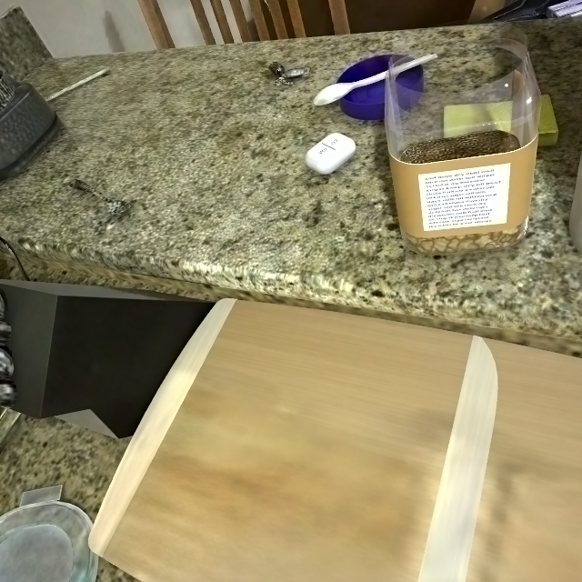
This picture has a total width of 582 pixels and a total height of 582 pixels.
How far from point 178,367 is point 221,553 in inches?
8.57

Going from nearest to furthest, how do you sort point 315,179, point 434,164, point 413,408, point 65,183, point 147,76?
point 434,164
point 413,408
point 315,179
point 65,183
point 147,76

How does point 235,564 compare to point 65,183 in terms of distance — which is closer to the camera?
point 235,564

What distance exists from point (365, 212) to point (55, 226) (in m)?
0.427

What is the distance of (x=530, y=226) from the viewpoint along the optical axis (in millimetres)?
496

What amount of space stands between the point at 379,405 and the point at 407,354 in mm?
65

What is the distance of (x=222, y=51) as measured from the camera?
2.957ft

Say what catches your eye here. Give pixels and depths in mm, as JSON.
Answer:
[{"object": "clear jar", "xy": [434, 132], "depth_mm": 393}, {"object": "white spoon", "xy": [327, 96], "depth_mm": 675}]

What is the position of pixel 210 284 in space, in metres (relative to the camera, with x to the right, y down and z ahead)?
(-0.093, -0.008, 0.602)

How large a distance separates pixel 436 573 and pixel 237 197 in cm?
44.8

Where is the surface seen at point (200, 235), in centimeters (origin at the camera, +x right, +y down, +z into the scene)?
(-10.8, -6.6, 61.8)

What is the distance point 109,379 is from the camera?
0.534m

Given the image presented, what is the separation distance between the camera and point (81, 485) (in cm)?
58.7

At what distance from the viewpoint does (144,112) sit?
84.2 cm

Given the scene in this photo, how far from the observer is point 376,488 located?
47.3cm

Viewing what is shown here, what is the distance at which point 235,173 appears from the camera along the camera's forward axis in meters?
0.674

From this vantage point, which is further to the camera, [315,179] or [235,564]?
[315,179]

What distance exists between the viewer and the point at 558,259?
0.466 meters
